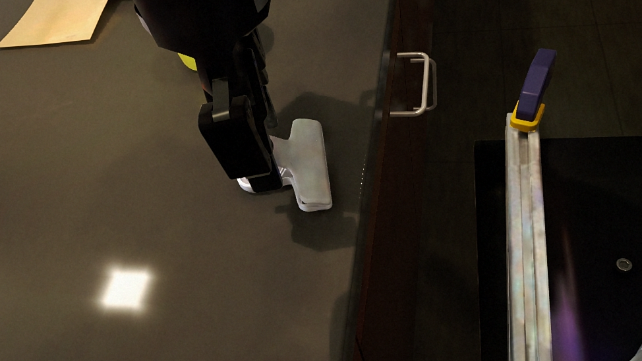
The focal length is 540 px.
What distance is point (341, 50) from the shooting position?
51.0 cm

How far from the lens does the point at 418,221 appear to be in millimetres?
1271

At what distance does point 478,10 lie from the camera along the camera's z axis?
1992mm

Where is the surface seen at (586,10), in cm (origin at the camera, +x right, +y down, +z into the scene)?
(91.7, -58.7, 188.1)

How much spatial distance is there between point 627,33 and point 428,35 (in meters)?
0.708

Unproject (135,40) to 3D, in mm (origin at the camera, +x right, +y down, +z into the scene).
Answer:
(-202, -152, 586)

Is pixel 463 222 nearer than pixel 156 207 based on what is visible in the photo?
No

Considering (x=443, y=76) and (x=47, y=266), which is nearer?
(x=47, y=266)

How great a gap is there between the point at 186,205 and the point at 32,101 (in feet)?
0.817

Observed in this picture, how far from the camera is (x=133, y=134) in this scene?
0.488m

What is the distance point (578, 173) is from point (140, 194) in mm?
364

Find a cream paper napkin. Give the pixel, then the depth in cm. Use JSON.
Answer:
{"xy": [58, 14], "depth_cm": 64.1}

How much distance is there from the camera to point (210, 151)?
0.456m

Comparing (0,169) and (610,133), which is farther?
(610,133)

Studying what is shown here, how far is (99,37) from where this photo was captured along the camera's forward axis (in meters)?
0.603

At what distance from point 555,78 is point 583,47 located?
0.179 metres

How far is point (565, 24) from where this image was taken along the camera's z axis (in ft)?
6.092

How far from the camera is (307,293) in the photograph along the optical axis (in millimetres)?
355

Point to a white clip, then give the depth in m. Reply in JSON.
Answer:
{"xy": [305, 175], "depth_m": 0.396}
